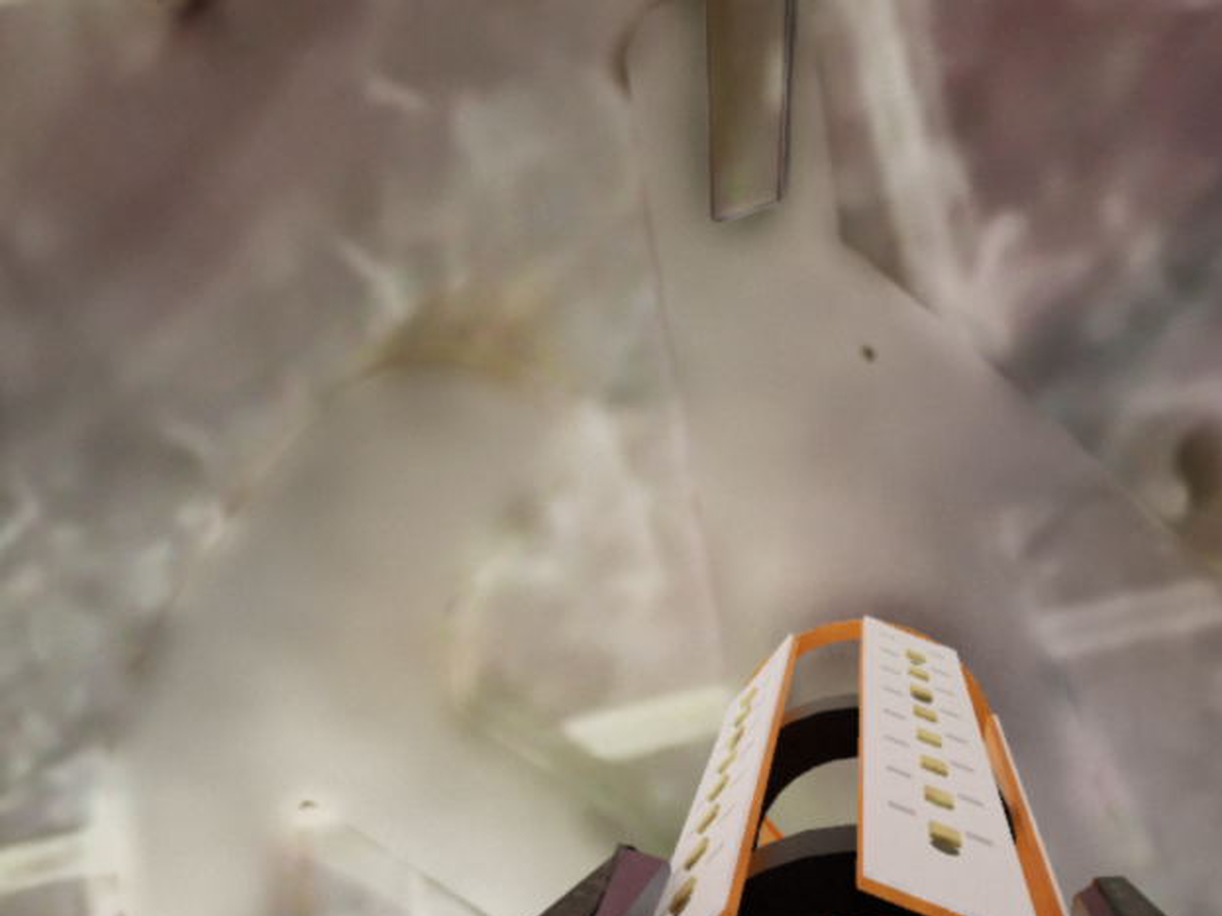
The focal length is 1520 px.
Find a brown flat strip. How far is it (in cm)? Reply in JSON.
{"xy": [752, 91], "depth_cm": 22.4}
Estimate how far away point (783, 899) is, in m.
0.123
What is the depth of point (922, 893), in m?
0.111
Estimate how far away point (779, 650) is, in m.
0.215
